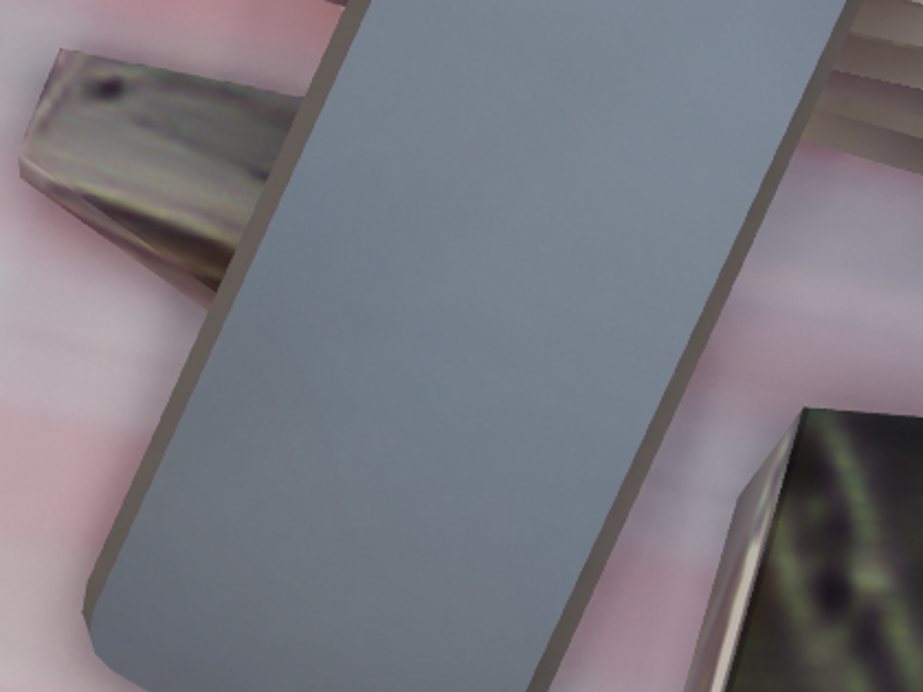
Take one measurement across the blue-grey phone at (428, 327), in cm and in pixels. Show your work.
Actual span: about 7.4 cm
Edge pixels: (239, 241), (663, 434)
Span in pixels = sqrt((663 - 239)^2 + (434 - 241)^2) = 466 px
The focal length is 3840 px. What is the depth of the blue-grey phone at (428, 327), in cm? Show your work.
Depth = focal length * actual span / span in pixels = 3840 * 7.4 / 466 = 61.0 cm
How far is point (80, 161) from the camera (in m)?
0.660
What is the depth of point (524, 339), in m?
0.604
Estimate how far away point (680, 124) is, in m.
0.600
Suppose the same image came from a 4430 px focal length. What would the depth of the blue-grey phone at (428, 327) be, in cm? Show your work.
Depth = focal length * actual span / span in pixels = 4430 * 7.4 / 466 = 70.3 cm
